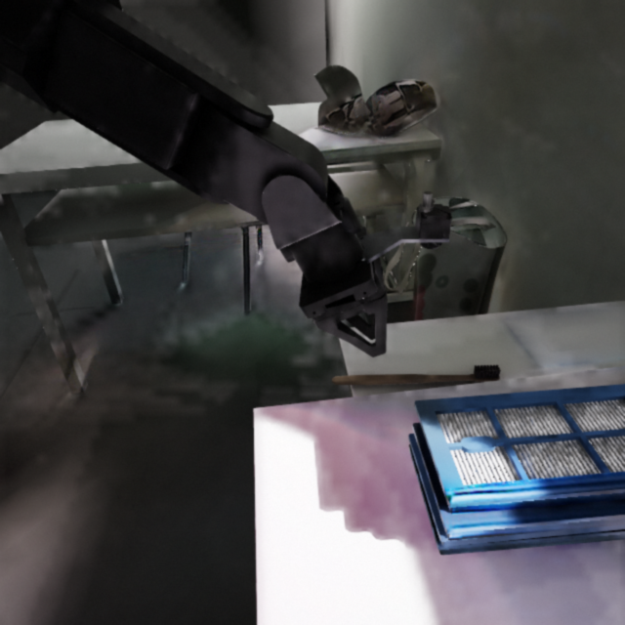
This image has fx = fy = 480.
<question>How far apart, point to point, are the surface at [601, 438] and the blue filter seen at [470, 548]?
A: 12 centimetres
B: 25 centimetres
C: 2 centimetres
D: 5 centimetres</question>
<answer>A</answer>
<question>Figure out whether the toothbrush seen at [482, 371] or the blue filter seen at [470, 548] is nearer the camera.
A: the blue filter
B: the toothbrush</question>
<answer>A</answer>
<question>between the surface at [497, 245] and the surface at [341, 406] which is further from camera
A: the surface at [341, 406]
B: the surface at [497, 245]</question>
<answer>B</answer>
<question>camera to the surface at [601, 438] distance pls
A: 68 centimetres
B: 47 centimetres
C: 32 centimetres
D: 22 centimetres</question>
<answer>C</answer>
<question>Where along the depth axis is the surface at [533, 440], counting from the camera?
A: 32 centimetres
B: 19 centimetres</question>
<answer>A</answer>
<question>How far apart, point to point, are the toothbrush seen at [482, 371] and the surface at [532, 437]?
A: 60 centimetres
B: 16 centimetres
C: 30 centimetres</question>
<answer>B</answer>
